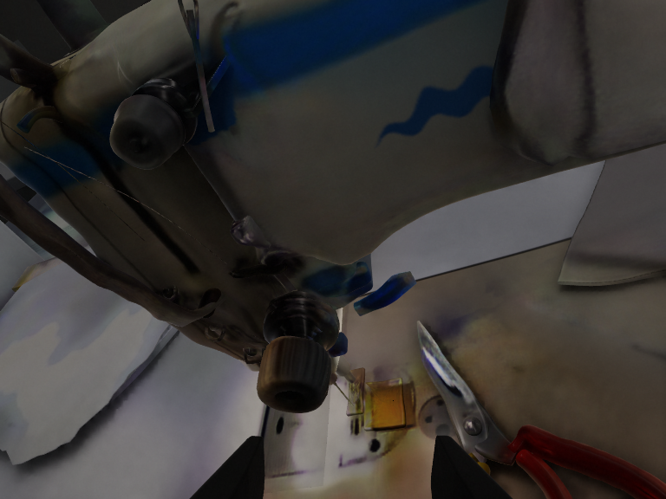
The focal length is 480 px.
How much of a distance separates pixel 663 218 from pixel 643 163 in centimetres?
5.4

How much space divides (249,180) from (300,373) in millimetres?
57

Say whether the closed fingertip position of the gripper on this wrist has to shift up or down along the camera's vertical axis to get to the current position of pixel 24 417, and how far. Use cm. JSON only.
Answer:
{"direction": "down", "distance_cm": 9.3}

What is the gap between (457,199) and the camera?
0.13 m

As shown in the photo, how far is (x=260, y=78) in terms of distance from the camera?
0.11m

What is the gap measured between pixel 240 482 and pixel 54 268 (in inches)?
25.45

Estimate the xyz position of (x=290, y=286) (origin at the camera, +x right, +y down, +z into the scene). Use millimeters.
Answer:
(-15, 13, 166)

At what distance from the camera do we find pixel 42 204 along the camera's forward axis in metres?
1.07

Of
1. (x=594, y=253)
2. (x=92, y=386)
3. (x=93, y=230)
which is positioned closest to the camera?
(x=93, y=230)

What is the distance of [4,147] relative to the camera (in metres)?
0.14

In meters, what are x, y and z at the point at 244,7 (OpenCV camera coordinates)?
(-0.019, -0.052, 0.103)

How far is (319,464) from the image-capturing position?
26.1cm

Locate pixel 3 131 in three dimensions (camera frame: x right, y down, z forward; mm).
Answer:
(-93, -34, 136)

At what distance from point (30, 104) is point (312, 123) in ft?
0.26

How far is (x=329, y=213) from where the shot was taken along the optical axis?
13.3 cm

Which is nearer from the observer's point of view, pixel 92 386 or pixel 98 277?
pixel 98 277

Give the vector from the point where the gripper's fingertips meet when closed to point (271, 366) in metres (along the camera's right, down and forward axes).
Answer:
(-0.021, -0.012, 0.035)

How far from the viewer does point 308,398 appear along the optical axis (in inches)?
5.68

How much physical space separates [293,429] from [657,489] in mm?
183

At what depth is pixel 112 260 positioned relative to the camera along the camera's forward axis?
0.17 metres

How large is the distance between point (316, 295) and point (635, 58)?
4.22 inches

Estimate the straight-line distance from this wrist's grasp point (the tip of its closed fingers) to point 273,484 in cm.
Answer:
18.2

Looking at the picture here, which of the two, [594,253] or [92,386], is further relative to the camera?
[92,386]

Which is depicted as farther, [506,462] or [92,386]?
[92,386]

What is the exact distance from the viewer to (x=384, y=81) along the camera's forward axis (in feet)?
0.36

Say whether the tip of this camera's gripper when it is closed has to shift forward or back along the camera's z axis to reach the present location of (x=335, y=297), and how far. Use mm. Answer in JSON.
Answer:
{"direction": "forward", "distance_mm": 53}

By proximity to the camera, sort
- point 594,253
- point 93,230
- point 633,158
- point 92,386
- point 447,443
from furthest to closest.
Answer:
1. point 92,386
2. point 633,158
3. point 594,253
4. point 93,230
5. point 447,443
